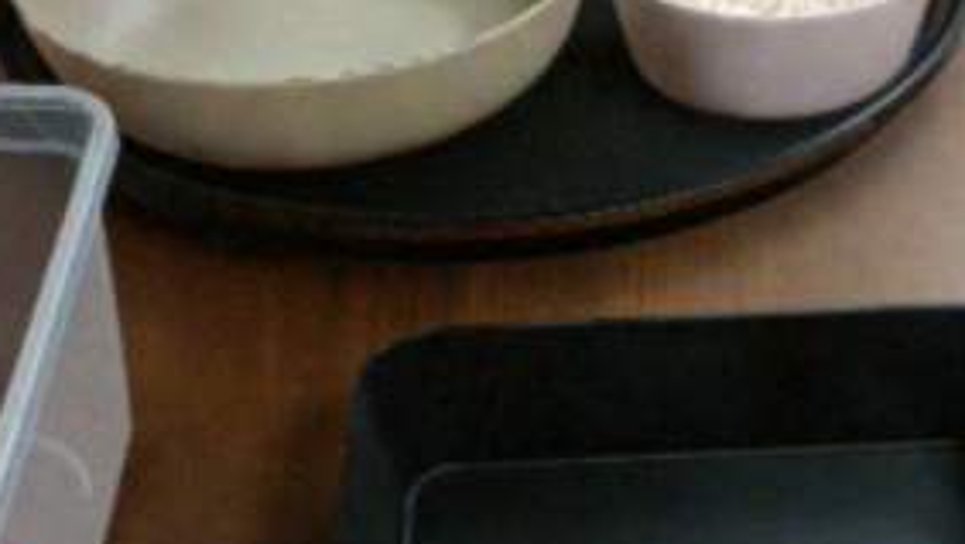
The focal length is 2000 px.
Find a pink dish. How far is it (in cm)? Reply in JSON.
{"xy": [696, 66], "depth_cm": 66.4}
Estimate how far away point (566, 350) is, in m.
0.537
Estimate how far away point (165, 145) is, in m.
0.652
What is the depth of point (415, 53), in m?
0.719
